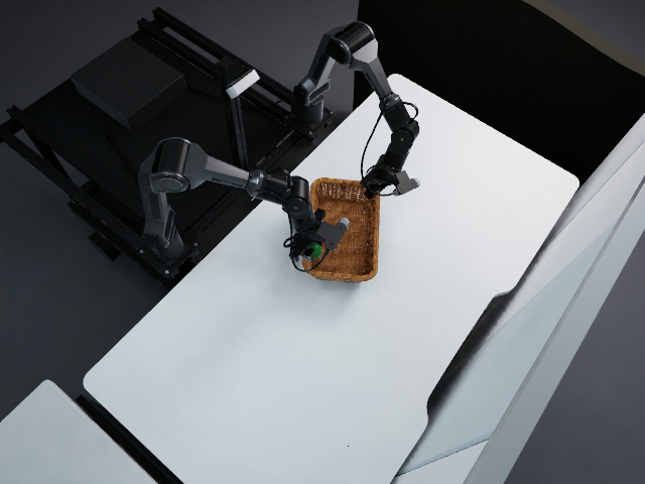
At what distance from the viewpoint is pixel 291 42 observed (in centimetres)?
288.1

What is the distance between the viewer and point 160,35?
175.2 cm

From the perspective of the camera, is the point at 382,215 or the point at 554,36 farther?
the point at 554,36

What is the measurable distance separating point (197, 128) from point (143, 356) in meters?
0.714

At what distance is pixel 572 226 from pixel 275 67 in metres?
1.956

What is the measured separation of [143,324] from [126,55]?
2.875 feet

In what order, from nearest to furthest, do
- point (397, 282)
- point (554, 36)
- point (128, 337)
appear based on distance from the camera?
point (128, 337), point (397, 282), point (554, 36)

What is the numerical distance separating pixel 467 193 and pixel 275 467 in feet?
3.049

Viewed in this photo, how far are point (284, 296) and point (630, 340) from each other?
160.3 cm

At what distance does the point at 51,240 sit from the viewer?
2246 millimetres

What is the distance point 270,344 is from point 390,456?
0.389m

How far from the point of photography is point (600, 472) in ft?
6.234

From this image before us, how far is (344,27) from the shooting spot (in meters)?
1.226

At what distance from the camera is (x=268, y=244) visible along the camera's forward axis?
143.9cm

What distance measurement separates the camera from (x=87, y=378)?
1.247 m

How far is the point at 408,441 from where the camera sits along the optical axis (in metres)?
1.212

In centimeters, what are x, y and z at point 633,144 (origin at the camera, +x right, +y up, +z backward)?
(75.3, 23.6, -125.3)

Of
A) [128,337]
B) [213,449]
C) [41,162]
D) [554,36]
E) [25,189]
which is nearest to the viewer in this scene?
[213,449]

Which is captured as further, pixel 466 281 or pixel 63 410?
pixel 466 281

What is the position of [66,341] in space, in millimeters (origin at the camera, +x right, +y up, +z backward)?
(-1013, -392, -2042)

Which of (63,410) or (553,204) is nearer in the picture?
(63,410)

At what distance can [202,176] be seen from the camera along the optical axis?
1.009 m

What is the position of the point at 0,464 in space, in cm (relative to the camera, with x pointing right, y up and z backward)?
(-71.7, -49.5, -115.2)
